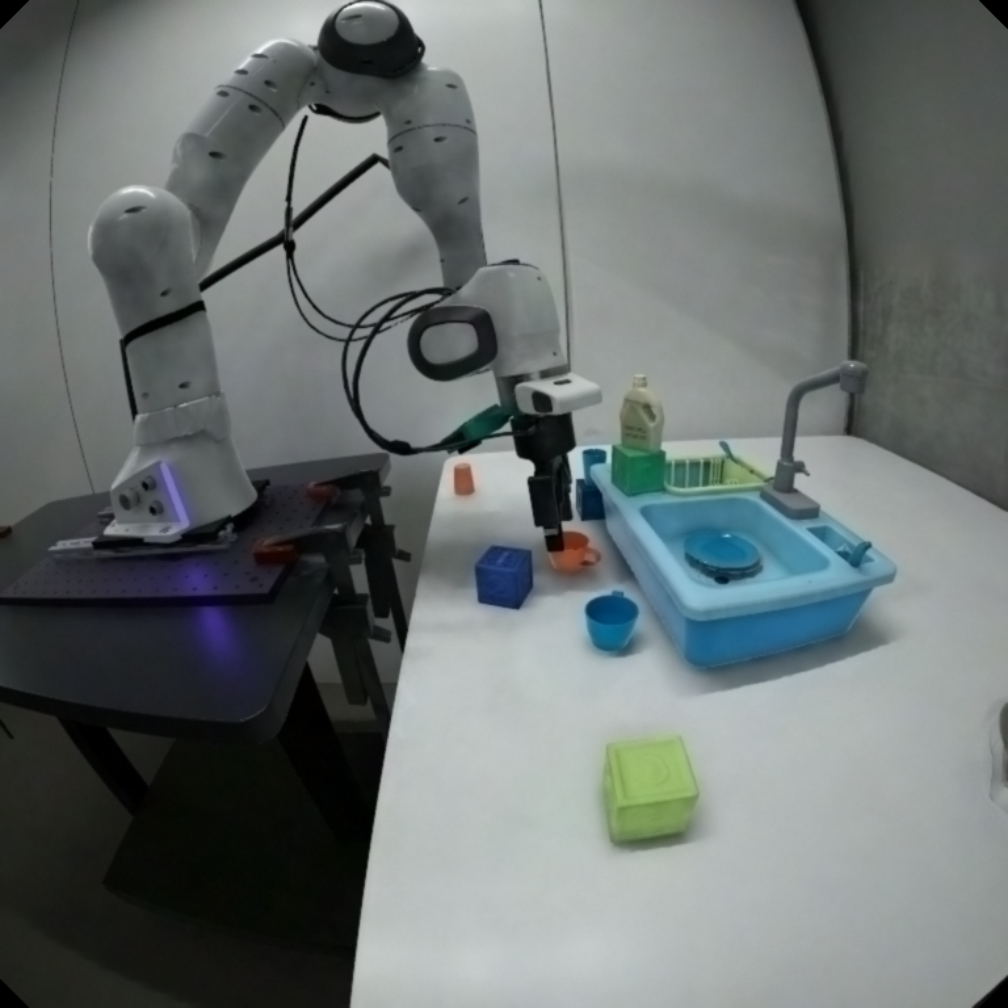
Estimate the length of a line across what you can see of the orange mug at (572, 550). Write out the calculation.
Actual size ~ 5.2 cm
Edges: (550, 557), (587, 546)
Size in pixels = sqrt((587 - 550)**2 + (557 - 546)**2) = 39 px
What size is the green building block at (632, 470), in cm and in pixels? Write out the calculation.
Actual size ~ 7.2 cm
Edges: (611, 469), (665, 472)
Size in pixels = sqrt((665 - 611)**2 + (472 - 469)**2) = 54 px
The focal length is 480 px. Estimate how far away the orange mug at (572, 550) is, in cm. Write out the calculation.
Depth = focal length * actual size / size in pixels = 480 * 5.2 / 39 = 64.0 cm
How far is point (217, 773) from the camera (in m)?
0.858
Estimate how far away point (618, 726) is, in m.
0.373
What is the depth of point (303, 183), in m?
0.881
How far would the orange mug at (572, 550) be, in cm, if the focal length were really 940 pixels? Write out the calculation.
Depth = focal length * actual size / size in pixels = 940 * 5.2 / 39 = 125.3 cm
